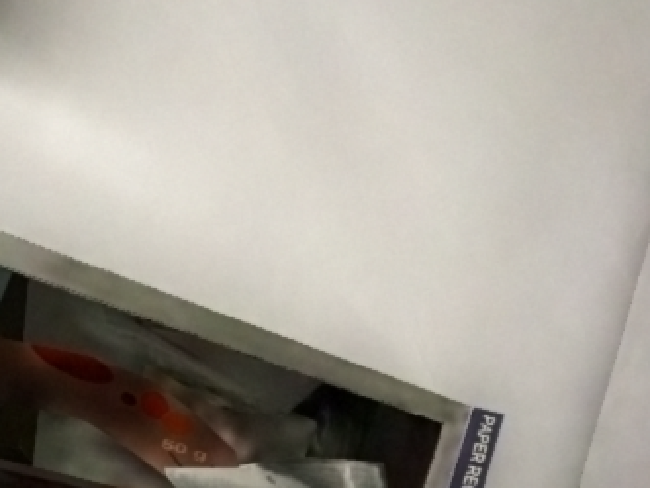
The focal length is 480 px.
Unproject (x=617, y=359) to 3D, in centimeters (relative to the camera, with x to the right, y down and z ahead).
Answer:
(23.1, 9.8, 39.5)

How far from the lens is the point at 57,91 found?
0.271 metres

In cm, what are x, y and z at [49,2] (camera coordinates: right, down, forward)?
(-15.3, -12.7, 27.8)

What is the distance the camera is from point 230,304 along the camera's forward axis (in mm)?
287

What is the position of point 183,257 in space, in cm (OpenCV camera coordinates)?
(-8.6, 1.1, 28.1)

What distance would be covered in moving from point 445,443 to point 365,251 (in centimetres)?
14.7

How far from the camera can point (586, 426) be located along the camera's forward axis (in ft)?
1.240

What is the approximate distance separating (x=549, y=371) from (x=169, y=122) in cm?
32.2

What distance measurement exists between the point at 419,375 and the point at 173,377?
0.333 m

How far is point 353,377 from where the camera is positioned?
0.308 m

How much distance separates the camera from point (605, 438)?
370mm

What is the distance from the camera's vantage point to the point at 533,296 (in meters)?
0.375

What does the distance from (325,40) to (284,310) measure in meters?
0.176

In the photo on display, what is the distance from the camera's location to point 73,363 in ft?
1.310

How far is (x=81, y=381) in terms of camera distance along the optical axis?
1.303 feet

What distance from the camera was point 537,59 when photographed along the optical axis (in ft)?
1.330
